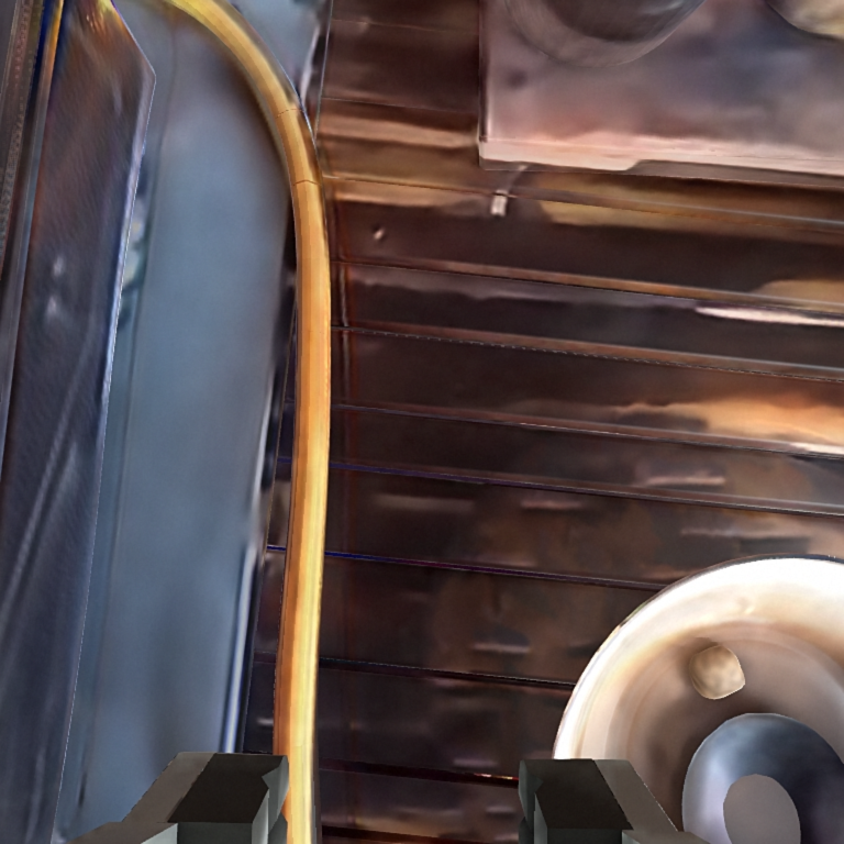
Centering the tool tip on the orange gas hose at pixel (298, 811) calls for a sideways translation of 44 mm left.
The range from the camera to the orange gas hose at pixel (298, 811) is 211 mm.
Lining up the fingers on the spot at pixel (306, 318) means moving them 50 mm left and 112 mm up.
Using the gripper's own axes, the move from the fingertips to the spot at pixel (266, 430) is 71 mm left, 62 mm up and 180 mm forward.
